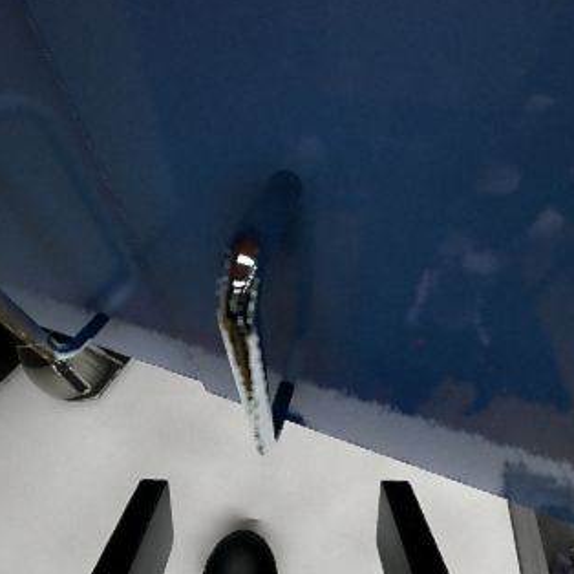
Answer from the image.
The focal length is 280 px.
Prompt: Looking at this photo, would you say point column 53, row 247 is nearer to the camera than the black bowl located at column 249, row 569? (Y/N)
Response: Y.

Prompt: Relative to the camera, is point column 404, row 478 farther off than point column 233, row 90? (Y/N)
Response: Y.

Prompt: Not the pixel distance, the real one: how far is point column 505, row 339 from the black bowl located at column 249, row 569? Use a full sentence.
Response: In the real scene, point column 505, row 339 and the black bowl located at column 249, row 569 are separated by 27.2 inches, point to point.

Prompt: Which is the closer of the two, point column 419, row 481 or point column 505, row 339? Use a full sentence.
Response: In the depth comparison of point column 419, row 481 and point column 505, row 339, the closer one is point column 505, row 339.

Prompt: Could you work out the distance between point column 183, row 218 and point column 53, row 81? Use a full sentence.
Response: The distance of point column 183, row 218 from point column 53, row 81 is about 1.6 inches.

Prompt: How far is point column 183, row 218 from me, looking through this camera? Use a full sentence.
Response: From the look of it, point column 183, row 218 is 2.9 inches from the camera.

